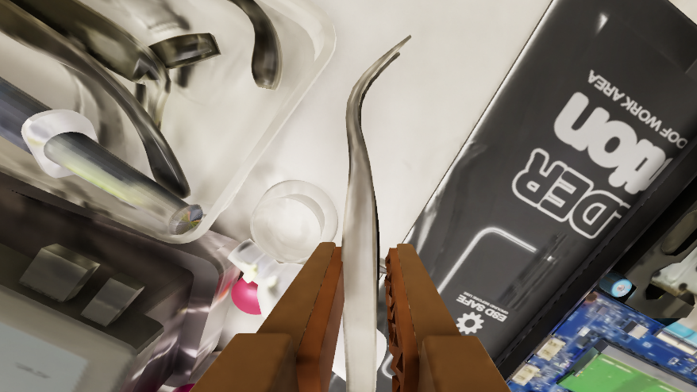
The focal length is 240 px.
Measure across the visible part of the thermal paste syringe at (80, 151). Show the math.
True size: about 2.3 cm
Opposite edges: (68, 176), (93, 127)
Apparent size = sqrt((93 - 68)^2 + (176 - 127)^2) = 55 px
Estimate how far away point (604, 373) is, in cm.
12.6
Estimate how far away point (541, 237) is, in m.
0.118
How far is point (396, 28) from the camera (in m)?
0.091
